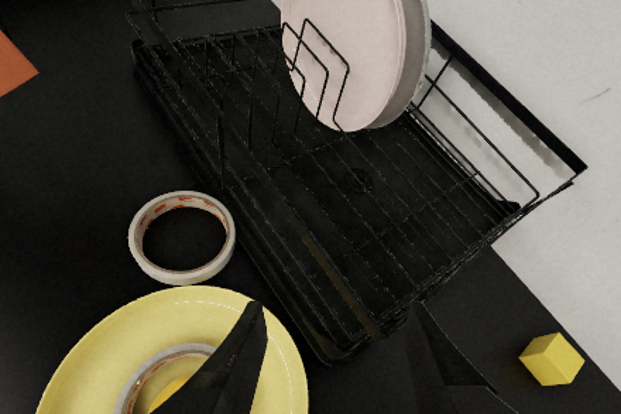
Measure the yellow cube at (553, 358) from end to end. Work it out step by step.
Physical size ≈ 4.8 cm
Opposite edges: (535, 377), (569, 343)
Size in pixels = √((569 - 535)² + (377 - 343)²) = 48 px
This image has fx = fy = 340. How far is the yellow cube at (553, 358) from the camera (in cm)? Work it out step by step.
Distance = focal length × physical size / size in pixels = 340 × 4.8 / 48 = 34.0 cm
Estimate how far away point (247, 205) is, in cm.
34.5
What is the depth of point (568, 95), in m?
0.35
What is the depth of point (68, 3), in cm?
43.1
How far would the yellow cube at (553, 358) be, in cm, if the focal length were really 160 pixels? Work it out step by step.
Distance = focal length × physical size / size in pixels = 160 × 4.8 / 48 = 16.0 cm
